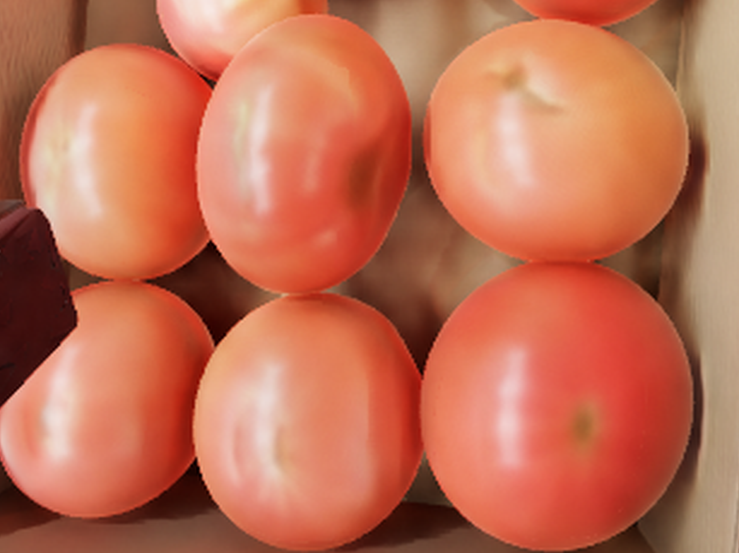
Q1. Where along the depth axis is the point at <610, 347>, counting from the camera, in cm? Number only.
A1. 19.6

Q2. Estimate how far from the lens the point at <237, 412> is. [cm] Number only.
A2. 22.7

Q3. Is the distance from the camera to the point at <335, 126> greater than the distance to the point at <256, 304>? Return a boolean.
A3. False

